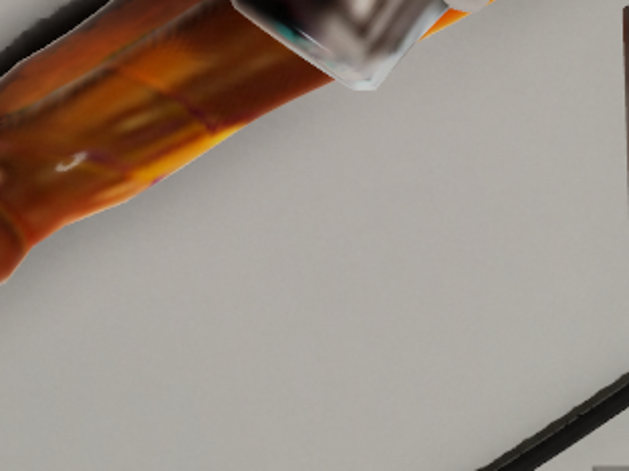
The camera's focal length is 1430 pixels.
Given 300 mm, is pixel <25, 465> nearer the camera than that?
yes

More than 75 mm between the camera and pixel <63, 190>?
yes

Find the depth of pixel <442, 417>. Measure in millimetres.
199 mm

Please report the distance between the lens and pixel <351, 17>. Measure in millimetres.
93 mm

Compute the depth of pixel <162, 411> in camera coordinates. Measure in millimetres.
180 mm

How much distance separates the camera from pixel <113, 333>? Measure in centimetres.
17.5 cm

